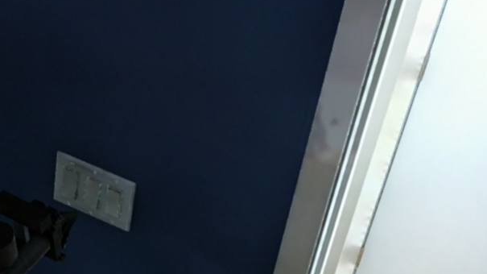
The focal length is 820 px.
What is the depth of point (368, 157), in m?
2.608
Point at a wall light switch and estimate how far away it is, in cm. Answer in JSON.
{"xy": [125, 219], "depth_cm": 151.8}
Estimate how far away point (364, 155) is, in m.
2.610
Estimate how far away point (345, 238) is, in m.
2.786
